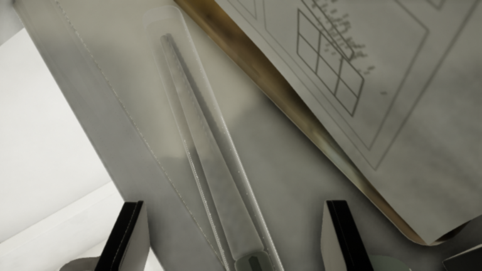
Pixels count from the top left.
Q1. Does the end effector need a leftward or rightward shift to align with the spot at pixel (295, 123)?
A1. right

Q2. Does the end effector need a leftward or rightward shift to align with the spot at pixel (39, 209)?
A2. left

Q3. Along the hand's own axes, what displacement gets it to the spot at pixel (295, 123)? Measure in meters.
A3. right by 0.024, up by 0.022 and forward by 0.033

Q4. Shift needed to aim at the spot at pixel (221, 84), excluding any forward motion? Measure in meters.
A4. left by 0.007 and up by 0.034

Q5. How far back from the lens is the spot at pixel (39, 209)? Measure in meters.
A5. 0.514

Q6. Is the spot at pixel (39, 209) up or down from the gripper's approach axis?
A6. down

